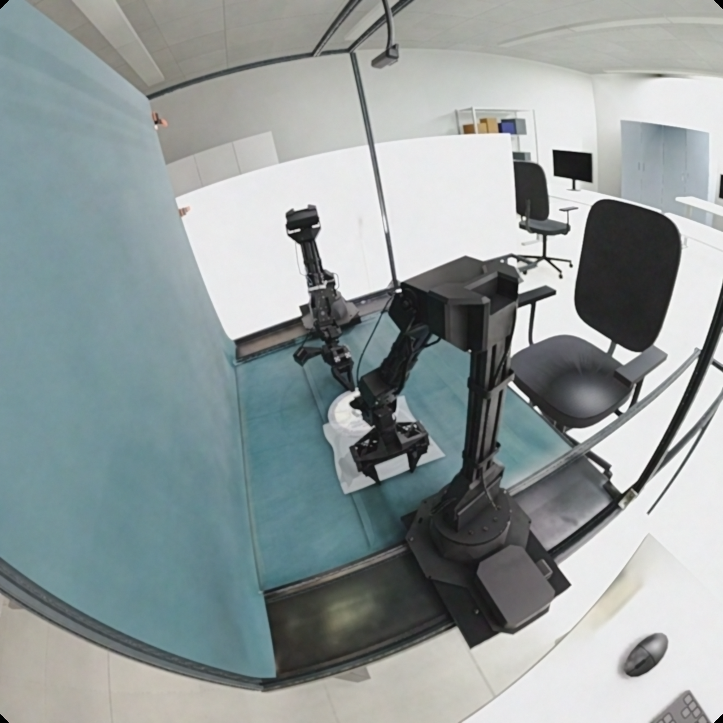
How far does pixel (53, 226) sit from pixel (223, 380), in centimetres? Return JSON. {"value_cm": 76.8}
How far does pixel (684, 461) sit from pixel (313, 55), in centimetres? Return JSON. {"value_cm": 194.5}
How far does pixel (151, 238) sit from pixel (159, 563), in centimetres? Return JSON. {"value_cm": 66.5}
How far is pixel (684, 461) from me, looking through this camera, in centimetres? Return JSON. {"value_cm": 83.4}
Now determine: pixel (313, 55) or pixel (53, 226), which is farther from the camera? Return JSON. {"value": "pixel (313, 55)"}
